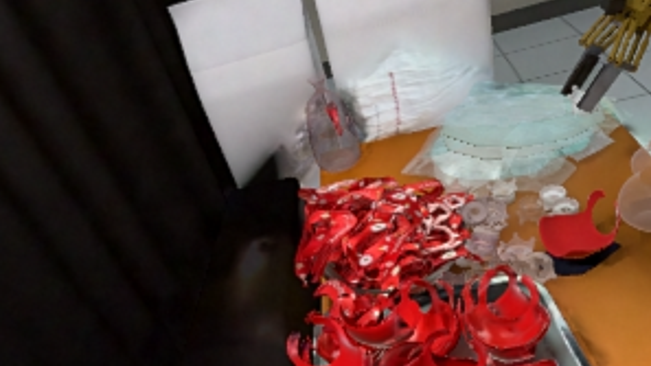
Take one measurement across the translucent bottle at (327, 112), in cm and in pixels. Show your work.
Real size ≈ 20.7 cm
Endpoints: (320, 74), (339, 170)
Size in the image = √((339 - 320)² + (170 - 74)²) = 98 px
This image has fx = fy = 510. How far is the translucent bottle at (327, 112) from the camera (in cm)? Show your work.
Distance from the camera = focal length · real size / size in the image = 510 · 20.7 / 98 = 107.7 cm
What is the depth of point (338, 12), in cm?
106.6
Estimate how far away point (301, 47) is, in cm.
112.9
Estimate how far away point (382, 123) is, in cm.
118.4
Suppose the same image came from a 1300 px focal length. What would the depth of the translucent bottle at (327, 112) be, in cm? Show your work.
Distance from the camera = focal length · real size / size in the image = 1300 · 20.7 / 98 = 274.6 cm
